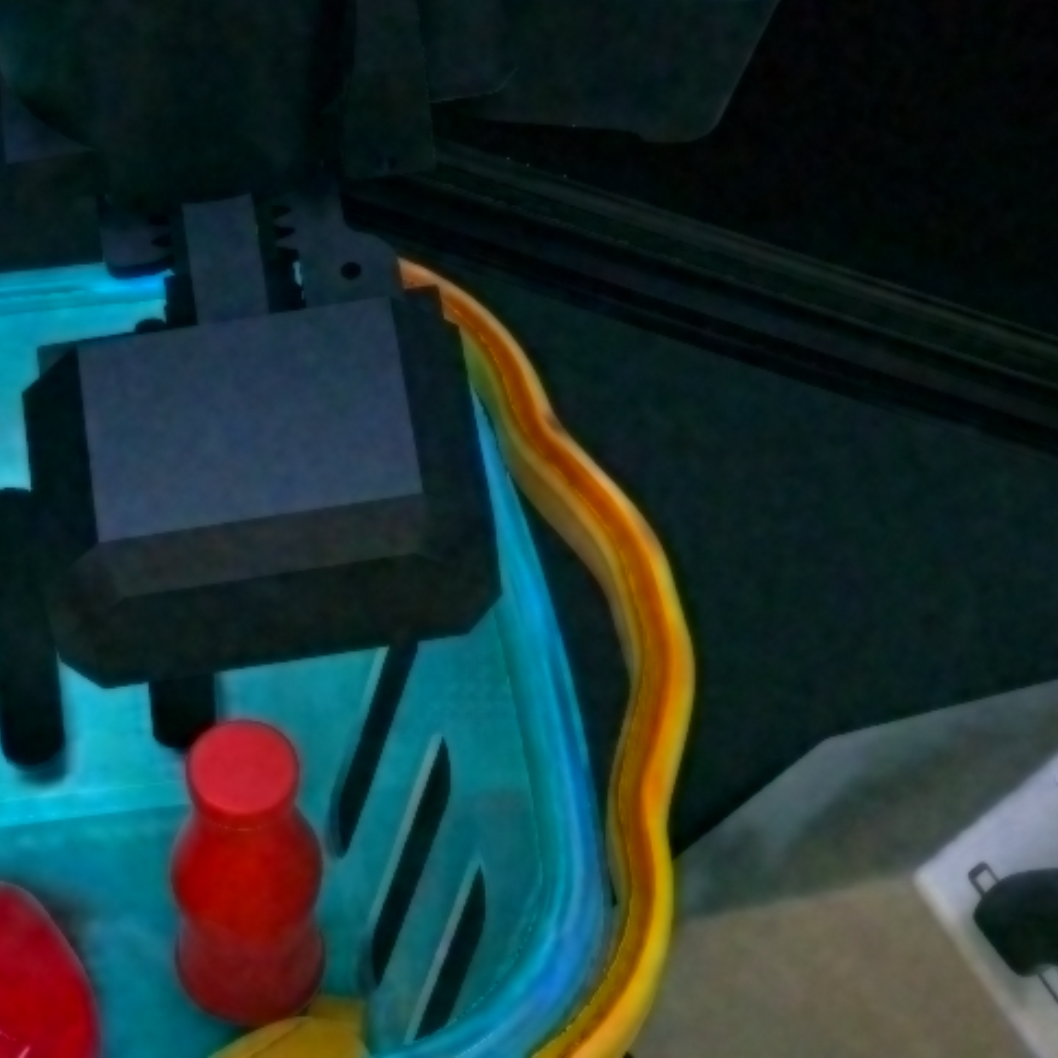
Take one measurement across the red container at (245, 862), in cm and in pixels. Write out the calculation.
Physical span ~ 2.9 cm
Opposite edges: (170, 874), (323, 870)
Span in the image = sqrt((323 - 170)**2 + (874 - 870)**2) = 153 px
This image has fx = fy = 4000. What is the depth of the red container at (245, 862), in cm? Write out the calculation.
Distance = focal length * physical span / span in the image = 4000 * 2.9 / 153 = 75.8 cm
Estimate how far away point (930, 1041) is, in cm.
67.6
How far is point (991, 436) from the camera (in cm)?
87.0
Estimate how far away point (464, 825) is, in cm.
71.6
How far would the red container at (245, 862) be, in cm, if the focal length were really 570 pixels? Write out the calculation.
Distance = focal length * physical span / span in the image = 570 * 2.9 / 153 = 10.8 cm
